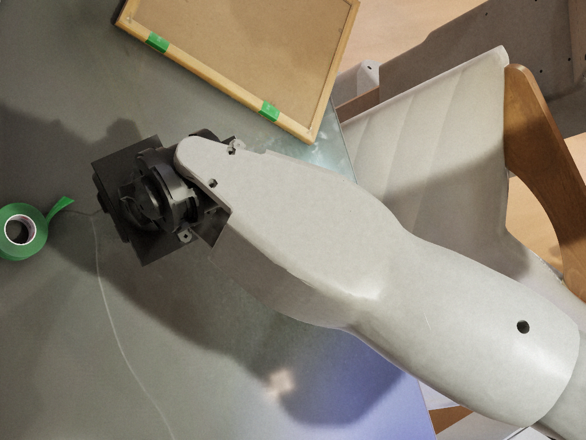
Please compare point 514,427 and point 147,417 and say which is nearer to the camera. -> point 147,417
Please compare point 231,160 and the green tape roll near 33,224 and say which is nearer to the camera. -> point 231,160
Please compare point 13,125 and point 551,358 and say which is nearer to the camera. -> point 551,358
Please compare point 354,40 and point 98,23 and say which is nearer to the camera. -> point 98,23
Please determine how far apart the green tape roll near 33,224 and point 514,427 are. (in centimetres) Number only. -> 80.0
